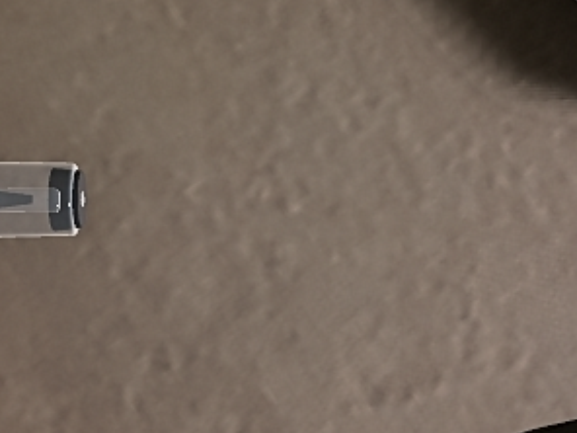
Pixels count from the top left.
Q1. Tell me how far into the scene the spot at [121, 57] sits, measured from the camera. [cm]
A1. about 22.0 centimetres

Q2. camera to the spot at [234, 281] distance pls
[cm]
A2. about 22.3 centimetres

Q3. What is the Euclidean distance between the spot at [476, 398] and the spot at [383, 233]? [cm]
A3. about 3.2 centimetres

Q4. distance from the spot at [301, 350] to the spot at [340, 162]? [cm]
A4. about 3.2 centimetres

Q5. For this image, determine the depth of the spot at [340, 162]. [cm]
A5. about 22.2 centimetres

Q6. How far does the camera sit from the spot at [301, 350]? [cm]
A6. about 22.5 centimetres

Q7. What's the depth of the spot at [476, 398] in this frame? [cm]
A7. about 22.6 centimetres

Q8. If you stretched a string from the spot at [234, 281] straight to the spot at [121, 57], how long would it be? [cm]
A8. about 4.2 centimetres

